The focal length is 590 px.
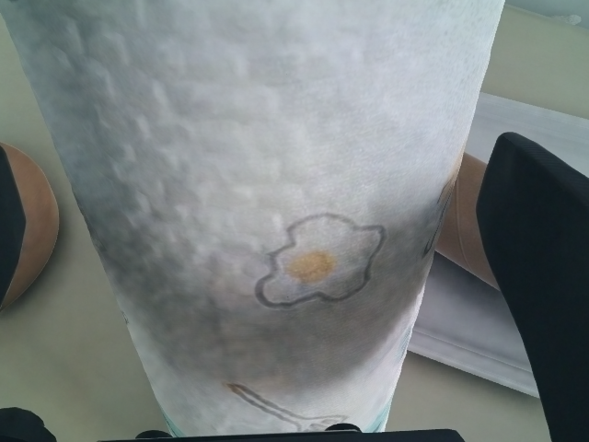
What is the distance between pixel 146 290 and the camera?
0.362ft

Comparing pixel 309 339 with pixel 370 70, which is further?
pixel 309 339

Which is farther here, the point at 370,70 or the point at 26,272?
the point at 26,272

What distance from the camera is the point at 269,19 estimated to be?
0.205 ft

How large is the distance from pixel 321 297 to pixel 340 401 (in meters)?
0.048

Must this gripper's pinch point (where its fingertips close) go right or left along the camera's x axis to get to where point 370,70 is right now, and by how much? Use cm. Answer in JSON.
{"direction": "right", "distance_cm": 1.7}

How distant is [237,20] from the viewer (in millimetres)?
62

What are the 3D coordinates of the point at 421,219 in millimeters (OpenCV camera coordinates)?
(22, 0, 103)

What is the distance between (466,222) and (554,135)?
5.65 inches

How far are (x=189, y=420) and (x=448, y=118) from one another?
0.108 metres

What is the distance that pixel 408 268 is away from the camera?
4.47 inches

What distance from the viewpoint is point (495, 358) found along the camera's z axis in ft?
0.874

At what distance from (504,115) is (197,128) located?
1.120 ft

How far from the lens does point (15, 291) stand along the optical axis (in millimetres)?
286

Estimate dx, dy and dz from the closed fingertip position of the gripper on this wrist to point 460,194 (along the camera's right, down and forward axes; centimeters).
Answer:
(8.4, -0.3, 14.4)

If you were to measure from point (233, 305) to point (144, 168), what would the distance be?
3.2 cm

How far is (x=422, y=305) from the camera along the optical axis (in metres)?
0.290

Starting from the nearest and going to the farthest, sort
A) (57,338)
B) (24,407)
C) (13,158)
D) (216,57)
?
1. (216,57)
2. (24,407)
3. (57,338)
4. (13,158)

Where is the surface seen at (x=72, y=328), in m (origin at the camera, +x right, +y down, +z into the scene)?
(-0.107, 0.051, 0.282)

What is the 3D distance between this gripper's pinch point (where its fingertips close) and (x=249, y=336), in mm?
34

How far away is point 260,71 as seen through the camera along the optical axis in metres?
0.067

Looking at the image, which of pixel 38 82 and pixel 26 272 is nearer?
pixel 38 82

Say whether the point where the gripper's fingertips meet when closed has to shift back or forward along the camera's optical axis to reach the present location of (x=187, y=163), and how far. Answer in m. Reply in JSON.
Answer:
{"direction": "back", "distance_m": 0.047}

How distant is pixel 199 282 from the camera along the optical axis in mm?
100

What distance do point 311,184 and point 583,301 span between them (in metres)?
0.049

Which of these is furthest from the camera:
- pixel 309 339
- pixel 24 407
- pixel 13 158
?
pixel 13 158

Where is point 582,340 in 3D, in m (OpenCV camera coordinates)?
(0.046, 0.019, 0.094)
